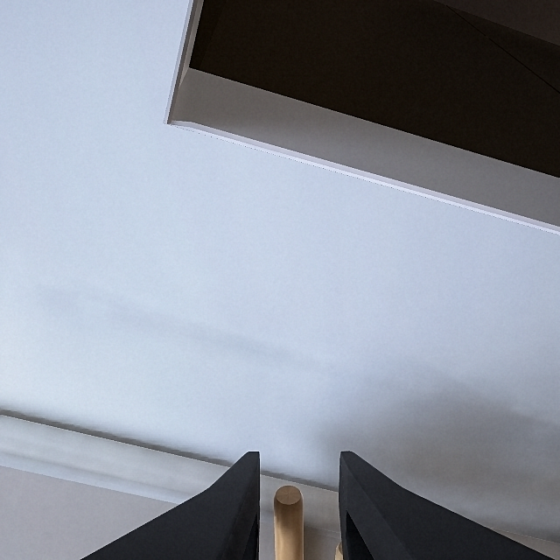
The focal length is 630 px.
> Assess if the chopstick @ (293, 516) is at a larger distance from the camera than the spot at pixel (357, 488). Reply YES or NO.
YES.
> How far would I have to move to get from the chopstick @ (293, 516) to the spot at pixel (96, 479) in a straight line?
0.047 m.
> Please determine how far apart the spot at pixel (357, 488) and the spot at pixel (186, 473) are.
0.056 m.
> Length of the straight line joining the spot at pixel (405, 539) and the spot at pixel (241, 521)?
0.028 m.
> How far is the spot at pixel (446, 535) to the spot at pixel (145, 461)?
0.090 m.
